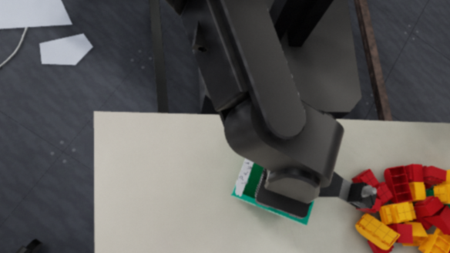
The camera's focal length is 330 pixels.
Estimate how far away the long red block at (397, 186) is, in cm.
58.7
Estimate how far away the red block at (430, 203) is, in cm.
53.8
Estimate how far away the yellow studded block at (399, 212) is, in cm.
60.3
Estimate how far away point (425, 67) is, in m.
1.68
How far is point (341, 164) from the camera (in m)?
0.59
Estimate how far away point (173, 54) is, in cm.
140.1
